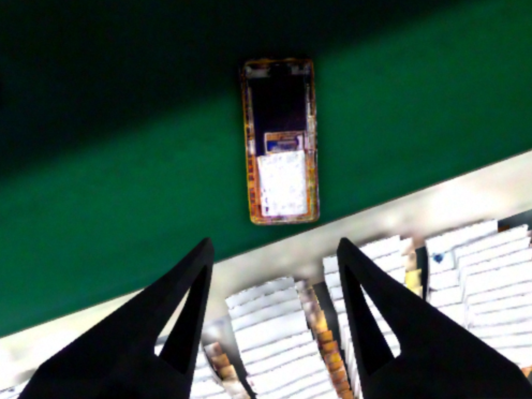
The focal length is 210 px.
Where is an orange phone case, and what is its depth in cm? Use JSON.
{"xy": [263, 88], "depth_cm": 15.4}
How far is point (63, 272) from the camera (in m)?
0.178
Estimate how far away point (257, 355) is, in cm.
16.1
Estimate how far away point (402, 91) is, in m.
0.161
